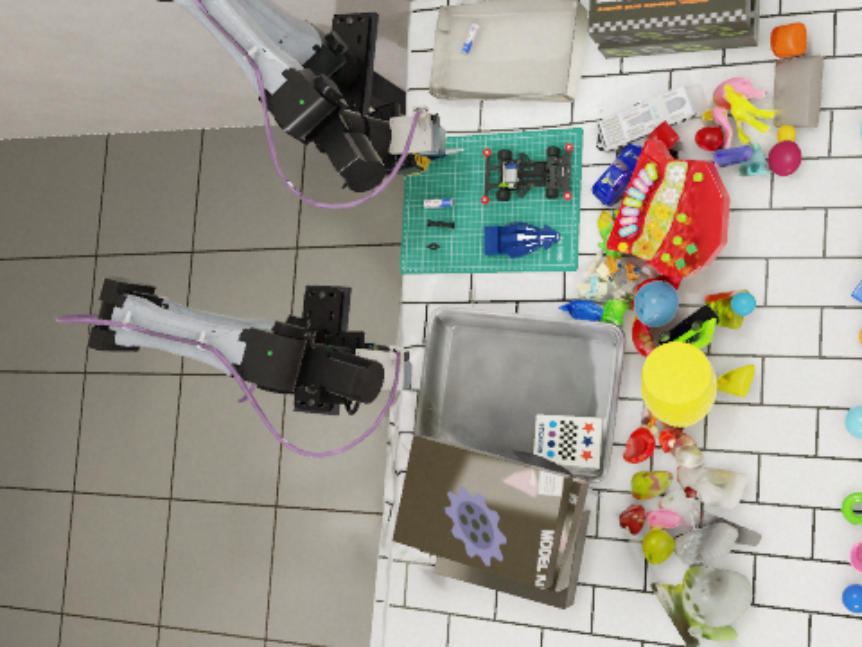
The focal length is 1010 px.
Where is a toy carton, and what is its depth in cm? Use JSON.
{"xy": [471, 527], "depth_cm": 136.4}
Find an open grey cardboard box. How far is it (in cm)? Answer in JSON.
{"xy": [525, 36], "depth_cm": 158.5}
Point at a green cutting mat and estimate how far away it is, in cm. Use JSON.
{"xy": [453, 256], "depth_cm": 159.3}
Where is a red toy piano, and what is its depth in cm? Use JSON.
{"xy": [670, 207], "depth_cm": 140.2}
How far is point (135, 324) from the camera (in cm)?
127.0
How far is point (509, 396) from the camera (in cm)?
153.7
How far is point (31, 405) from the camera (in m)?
2.891
